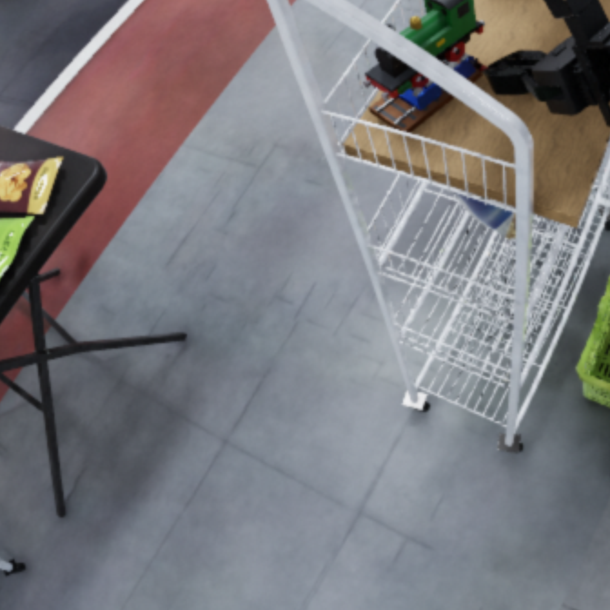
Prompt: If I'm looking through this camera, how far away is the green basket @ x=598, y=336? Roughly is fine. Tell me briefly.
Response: About 1.4m.

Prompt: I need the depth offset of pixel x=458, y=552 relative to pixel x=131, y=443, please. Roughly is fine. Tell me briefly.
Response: Estimated -0.3m.

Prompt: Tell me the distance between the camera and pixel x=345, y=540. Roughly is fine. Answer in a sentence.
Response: It's 1.5m away.

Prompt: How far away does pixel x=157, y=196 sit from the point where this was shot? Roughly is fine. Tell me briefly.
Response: Estimated at 2.1m.

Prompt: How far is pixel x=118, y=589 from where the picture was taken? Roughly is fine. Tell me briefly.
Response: 1.5m, roughly.

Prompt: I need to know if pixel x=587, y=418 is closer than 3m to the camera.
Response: Yes.

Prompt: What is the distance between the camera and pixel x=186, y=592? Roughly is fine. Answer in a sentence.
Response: It's roughly 1.5m from the lens.

